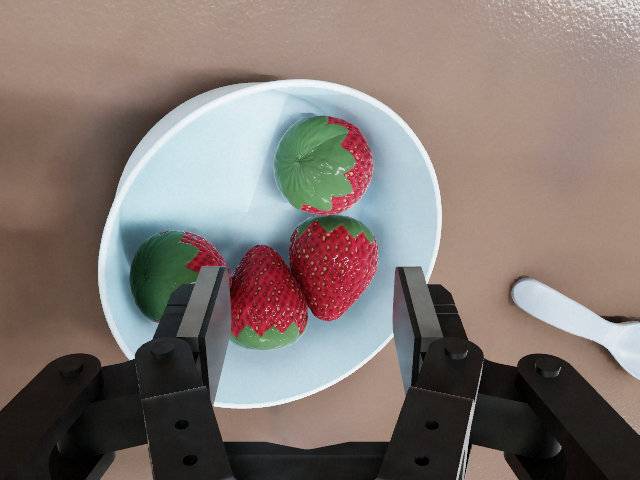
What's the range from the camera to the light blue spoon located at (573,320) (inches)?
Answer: About 13.5 in from the camera.
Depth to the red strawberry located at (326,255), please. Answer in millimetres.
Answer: 245 mm, roughly.
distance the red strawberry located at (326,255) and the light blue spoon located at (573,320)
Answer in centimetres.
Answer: ~16.3 cm
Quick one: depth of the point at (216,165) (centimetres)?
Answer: Looks like 24.6 cm.
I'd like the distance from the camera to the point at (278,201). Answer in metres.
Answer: Approximately 0.262 m.
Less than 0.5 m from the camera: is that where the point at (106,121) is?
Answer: Yep.
